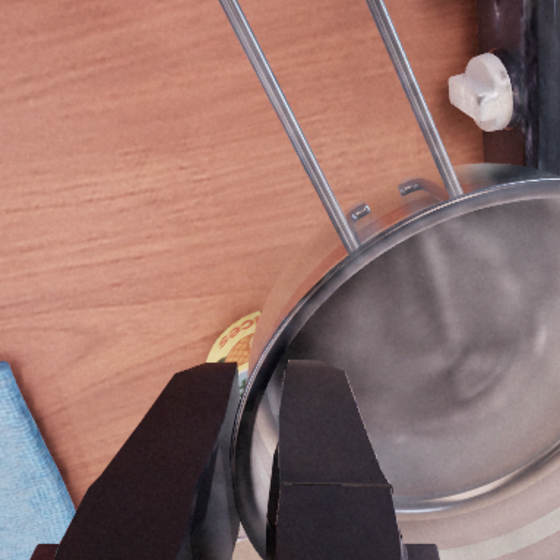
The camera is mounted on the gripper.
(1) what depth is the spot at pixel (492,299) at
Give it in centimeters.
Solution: About 12.1 cm
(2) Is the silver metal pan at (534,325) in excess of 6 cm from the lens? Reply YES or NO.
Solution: YES
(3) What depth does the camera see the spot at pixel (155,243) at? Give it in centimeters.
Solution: About 22.6 cm
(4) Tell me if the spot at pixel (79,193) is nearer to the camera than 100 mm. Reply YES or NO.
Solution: NO
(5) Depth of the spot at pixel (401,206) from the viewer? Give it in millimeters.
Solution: About 94 mm
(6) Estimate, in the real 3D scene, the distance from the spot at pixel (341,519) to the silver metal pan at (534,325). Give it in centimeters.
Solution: About 7.4 cm
